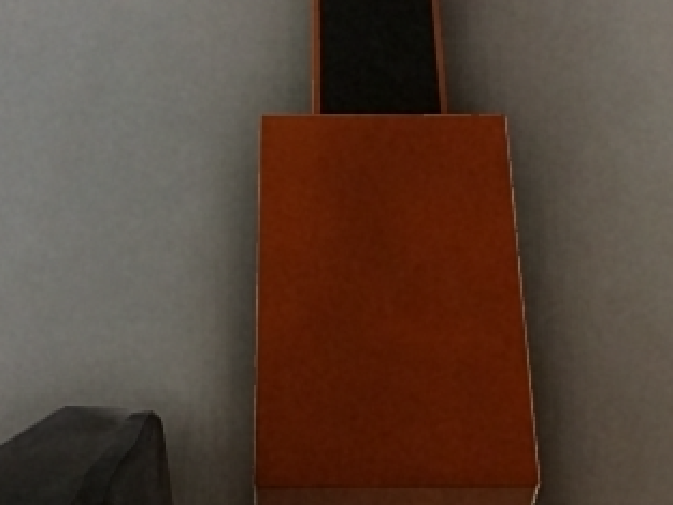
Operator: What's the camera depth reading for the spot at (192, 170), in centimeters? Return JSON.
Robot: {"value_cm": 11}
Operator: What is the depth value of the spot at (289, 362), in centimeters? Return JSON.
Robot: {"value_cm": 8}
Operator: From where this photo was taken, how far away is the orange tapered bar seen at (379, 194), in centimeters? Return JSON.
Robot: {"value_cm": 9}
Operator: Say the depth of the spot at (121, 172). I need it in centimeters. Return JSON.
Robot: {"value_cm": 11}
